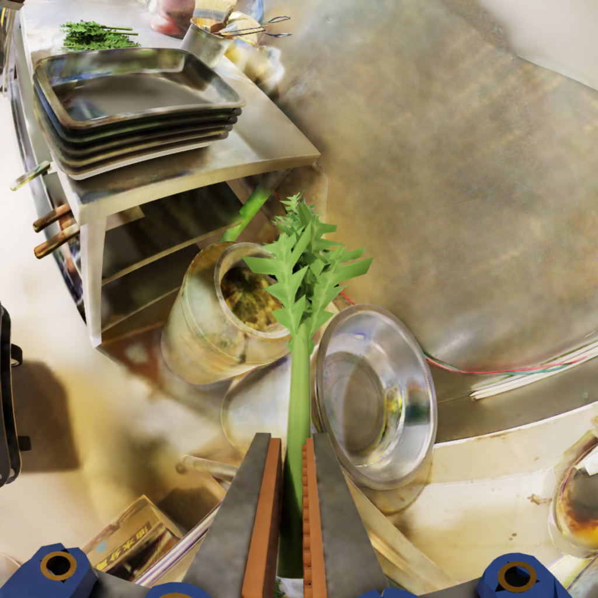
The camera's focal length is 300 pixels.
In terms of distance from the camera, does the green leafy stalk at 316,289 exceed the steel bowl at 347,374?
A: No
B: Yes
A: No

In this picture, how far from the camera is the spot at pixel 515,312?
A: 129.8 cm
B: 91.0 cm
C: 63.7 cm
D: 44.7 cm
C: 63.7 cm

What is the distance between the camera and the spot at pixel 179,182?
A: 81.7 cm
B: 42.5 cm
B: 42.5 cm

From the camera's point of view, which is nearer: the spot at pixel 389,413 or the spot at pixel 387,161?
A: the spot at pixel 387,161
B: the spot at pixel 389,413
A: the spot at pixel 387,161

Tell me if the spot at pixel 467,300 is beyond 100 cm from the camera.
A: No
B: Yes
A: No

